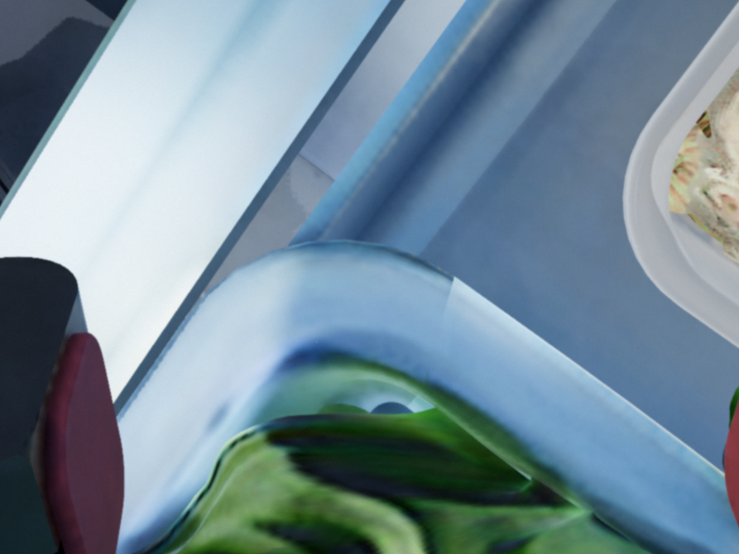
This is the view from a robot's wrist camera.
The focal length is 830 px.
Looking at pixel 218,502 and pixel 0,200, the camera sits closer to pixel 218,502.
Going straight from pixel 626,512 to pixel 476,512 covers 3.9 centimetres.
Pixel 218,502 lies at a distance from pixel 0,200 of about 63.3 centimetres.
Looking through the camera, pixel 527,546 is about 19.4 centimetres away.
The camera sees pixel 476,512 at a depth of 21.9 centimetres.
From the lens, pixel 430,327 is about 19.8 centimetres away.
